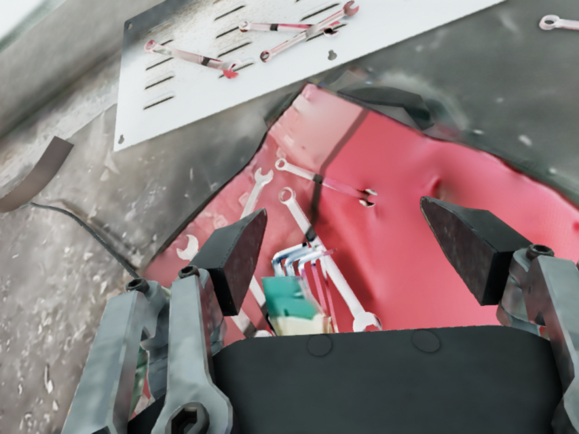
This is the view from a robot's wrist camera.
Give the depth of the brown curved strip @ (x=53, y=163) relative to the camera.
~44.1cm
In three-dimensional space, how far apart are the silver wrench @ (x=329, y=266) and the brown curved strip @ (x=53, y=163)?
~47.0cm
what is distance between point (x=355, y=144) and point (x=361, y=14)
~18.5cm
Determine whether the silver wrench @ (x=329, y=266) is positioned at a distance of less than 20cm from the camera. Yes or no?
No
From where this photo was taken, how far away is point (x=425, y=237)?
~22.3cm
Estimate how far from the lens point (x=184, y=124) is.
~37.4cm
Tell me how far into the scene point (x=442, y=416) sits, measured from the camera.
~3.5cm
